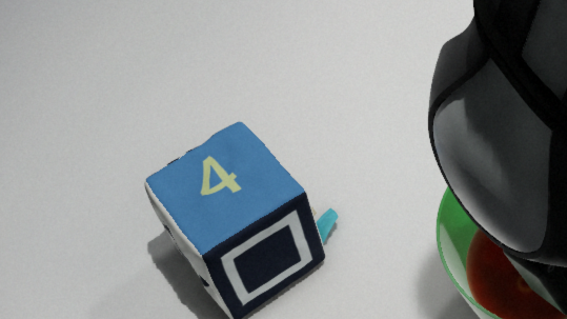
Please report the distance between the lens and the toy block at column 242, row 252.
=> 823 millimeters
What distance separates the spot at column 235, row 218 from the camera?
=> 817 millimeters
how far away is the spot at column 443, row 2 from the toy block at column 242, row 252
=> 293 millimeters
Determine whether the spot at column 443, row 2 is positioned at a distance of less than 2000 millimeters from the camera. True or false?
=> true
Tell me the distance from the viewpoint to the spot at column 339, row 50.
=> 998 millimeters
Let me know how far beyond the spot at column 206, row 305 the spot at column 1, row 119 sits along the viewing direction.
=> 145 millimeters
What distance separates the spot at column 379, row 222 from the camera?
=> 894 millimeters
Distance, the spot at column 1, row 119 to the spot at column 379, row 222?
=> 321 millimeters
